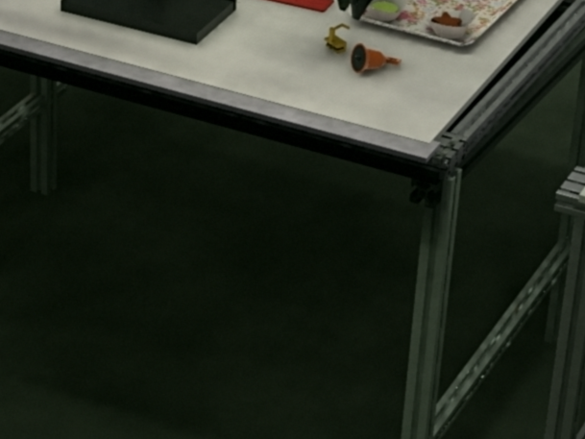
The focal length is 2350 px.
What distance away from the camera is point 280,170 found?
15.983 ft

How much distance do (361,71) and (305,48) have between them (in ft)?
0.398

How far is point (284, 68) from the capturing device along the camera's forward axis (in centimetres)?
359.2

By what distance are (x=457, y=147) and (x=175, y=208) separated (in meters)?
1.369

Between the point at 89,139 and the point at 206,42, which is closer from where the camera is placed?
the point at 206,42

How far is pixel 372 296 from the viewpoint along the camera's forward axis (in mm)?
4470

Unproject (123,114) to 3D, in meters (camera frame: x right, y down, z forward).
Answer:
(-0.363, -0.225, 5.043)

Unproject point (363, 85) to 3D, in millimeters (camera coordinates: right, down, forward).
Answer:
(107, -202, 3557)

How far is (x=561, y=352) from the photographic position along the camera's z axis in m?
3.458

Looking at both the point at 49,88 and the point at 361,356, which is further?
the point at 49,88

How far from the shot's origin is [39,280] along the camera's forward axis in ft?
14.612

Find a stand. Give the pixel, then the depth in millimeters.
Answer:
(115, 6), 3702 millimeters

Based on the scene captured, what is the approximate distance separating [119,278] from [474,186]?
32.33 inches

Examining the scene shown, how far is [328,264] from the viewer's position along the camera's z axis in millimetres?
4561

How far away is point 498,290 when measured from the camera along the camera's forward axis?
451.4 centimetres

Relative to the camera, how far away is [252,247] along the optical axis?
460.1 centimetres

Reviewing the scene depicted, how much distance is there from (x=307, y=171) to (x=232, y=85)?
4.421 feet

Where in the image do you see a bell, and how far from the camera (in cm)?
(377,59), 358.7 cm

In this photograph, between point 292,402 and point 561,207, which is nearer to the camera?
point 561,207
